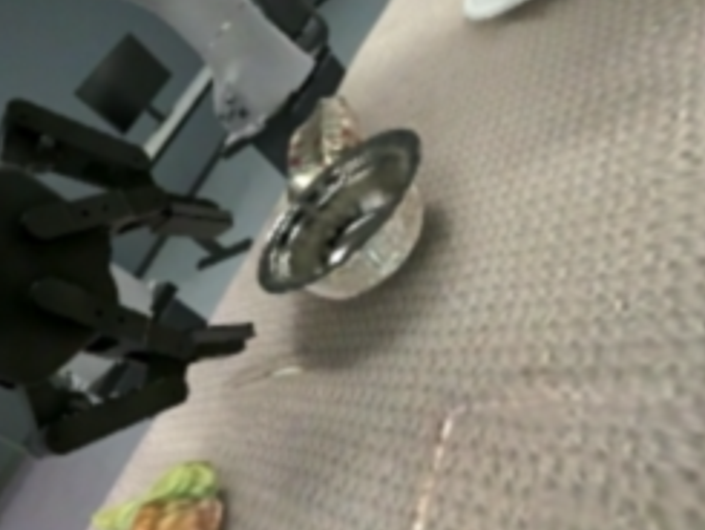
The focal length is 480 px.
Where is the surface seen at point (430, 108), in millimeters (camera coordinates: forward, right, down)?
(433, 51, -125)

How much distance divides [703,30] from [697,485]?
0.734ft

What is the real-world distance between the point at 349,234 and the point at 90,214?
0.721ft

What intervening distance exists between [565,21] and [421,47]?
7.57 inches

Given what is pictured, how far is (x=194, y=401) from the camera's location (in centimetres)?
36.7

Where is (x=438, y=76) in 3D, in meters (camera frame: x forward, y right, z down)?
(0.465, 0.061, -0.160)

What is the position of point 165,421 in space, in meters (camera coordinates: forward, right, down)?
(0.377, -0.167, 0.136)

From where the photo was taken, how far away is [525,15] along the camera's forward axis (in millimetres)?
426

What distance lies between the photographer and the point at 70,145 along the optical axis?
0.181 m

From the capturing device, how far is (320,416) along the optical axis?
0.861 feet

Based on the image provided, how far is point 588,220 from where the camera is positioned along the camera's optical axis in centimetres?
24.2

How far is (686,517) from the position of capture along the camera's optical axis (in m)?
0.146

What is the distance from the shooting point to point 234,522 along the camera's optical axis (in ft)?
0.808

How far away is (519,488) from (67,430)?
157mm

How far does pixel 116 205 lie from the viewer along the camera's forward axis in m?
0.181

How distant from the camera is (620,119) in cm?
27.4
